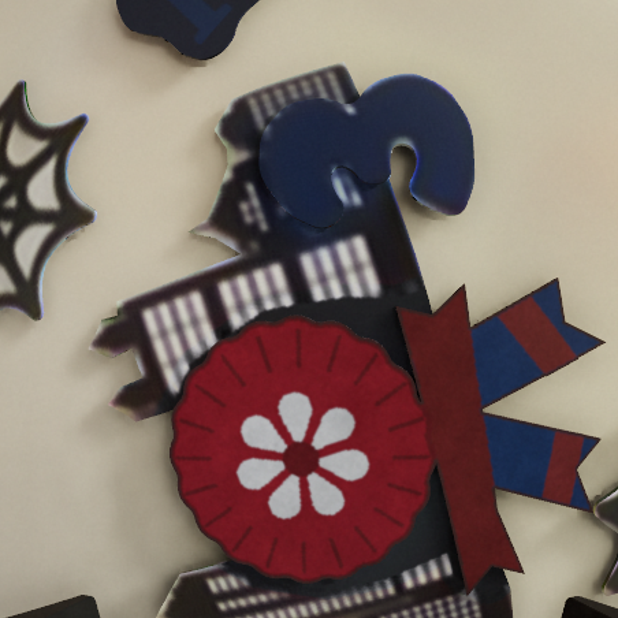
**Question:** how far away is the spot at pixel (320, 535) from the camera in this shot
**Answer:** 9.4 cm

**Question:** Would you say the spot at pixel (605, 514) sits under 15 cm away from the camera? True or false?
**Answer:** true

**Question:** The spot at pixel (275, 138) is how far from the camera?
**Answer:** 9.4 cm

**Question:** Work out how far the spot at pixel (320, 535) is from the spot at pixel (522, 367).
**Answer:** 5.3 cm

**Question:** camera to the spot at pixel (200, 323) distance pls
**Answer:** 9.7 cm

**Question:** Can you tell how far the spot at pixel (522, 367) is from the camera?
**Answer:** 9.2 cm

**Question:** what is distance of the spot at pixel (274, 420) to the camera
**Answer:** 9.5 cm

